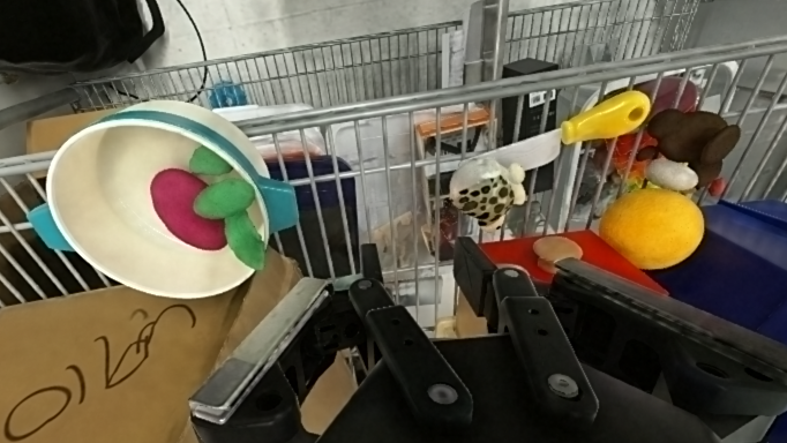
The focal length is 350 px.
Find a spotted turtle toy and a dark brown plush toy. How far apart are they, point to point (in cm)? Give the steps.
Spotted turtle toy: pixel (484, 182), depth ≈ 25.6 cm
Dark brown plush toy: pixel (699, 134), depth ≈ 25.0 cm
Difference across the image ≈ 15.6 cm
Depth difference = 25.6 − 25.0 = 0.6 cm
Distance = √(difference across the image² + depth difference²) = √(15.6² + 0.6²) = 15.6 cm
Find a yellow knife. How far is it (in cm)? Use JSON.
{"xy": [624, 115], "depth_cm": 24.5}
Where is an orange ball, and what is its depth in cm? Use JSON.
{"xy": [638, 226], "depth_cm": 26.8}
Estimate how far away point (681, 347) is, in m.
0.09
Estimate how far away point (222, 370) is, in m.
0.08
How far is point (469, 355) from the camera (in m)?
0.09
